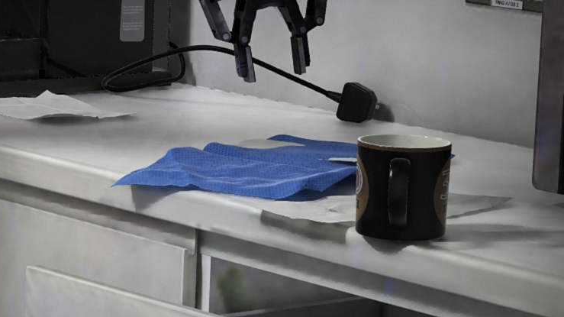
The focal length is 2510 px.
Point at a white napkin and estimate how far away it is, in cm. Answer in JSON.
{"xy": [460, 202], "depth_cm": 260.7}
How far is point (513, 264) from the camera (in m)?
2.292
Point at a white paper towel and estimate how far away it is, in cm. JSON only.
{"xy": [301, 210], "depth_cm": 252.6}
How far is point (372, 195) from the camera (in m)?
2.390
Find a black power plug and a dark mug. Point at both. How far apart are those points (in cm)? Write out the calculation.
Black power plug: pixel (356, 107), depth ≈ 320.3 cm
Dark mug: pixel (417, 176), depth ≈ 237.4 cm
Gap in the image plane ≈ 10.3 cm
Depth gap = 320.3 - 237.4 = 82.9 cm
Total distance = √(gap in the image plane² + depth gap²) = √(10.3² + 82.9²) = 83.5 cm
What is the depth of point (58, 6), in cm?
336.0
